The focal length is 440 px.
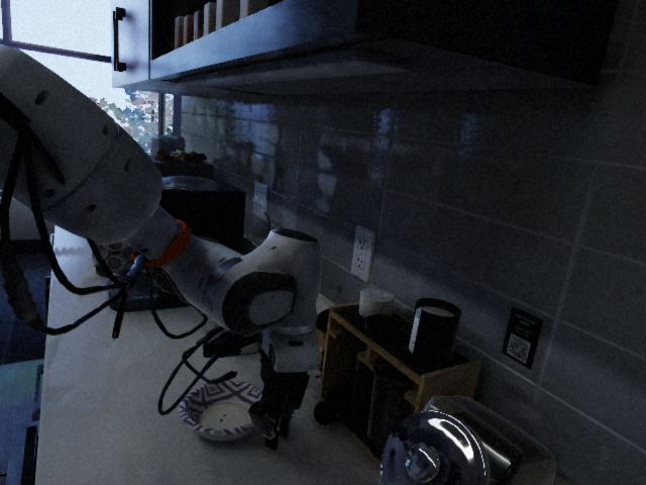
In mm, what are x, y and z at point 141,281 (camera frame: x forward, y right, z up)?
(1243, -515, -110)

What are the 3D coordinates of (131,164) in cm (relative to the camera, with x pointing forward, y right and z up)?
(39.7, -17.4, 7.1)

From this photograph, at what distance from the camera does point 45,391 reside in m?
0.799

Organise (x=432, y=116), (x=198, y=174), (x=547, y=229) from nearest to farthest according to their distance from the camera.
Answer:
(x=547, y=229)
(x=432, y=116)
(x=198, y=174)

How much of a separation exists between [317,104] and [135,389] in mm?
762

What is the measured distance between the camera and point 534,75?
0.481 metres

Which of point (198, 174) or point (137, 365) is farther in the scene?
point (198, 174)

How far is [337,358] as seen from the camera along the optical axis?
843 mm

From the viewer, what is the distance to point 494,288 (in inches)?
25.99

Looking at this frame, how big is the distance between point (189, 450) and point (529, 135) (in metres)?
0.694

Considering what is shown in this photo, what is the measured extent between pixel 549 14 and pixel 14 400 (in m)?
2.515

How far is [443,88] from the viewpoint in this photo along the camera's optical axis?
0.698m

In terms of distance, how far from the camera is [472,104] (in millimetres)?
680

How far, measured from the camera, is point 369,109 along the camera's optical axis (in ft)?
2.988

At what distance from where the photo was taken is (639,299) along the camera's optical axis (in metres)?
0.491

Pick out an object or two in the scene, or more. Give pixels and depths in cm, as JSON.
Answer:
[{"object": "black holder", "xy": [429, 317], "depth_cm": 62.3}, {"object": "white round container", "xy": [375, 296], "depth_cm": 77.8}]

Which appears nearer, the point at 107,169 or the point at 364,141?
the point at 107,169

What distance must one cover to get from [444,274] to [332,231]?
1.226ft
